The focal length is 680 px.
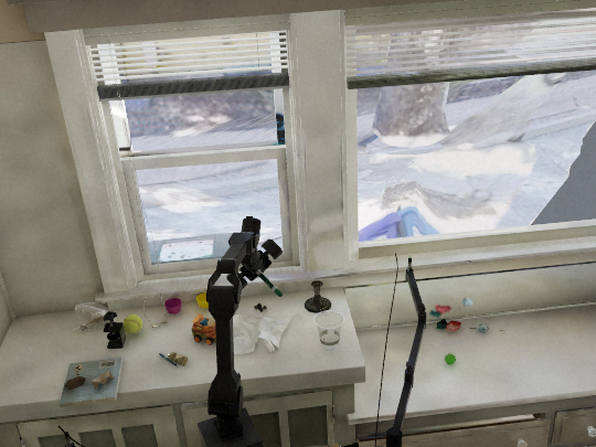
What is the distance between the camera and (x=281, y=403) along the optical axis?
6.905ft

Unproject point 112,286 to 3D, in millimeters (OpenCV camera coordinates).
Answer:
(-640, 217, 2337)

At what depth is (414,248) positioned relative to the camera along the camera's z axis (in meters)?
2.455

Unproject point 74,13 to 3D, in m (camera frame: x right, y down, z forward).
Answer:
(-0.627, -0.588, 1.919)

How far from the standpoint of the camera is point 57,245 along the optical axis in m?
2.266

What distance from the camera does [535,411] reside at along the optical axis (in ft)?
7.370

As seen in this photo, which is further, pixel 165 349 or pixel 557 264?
pixel 557 264

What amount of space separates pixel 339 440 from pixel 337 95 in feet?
3.650

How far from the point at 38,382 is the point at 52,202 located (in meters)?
0.567

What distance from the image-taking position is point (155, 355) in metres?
2.141

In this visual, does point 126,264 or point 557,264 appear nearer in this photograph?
point 126,264

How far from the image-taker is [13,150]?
210.6 centimetres

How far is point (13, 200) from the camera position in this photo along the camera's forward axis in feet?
7.147

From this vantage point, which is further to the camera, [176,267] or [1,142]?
[176,267]

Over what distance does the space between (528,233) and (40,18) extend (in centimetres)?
176.5

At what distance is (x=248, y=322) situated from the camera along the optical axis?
2.257 metres

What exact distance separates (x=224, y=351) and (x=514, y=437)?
1.089 m
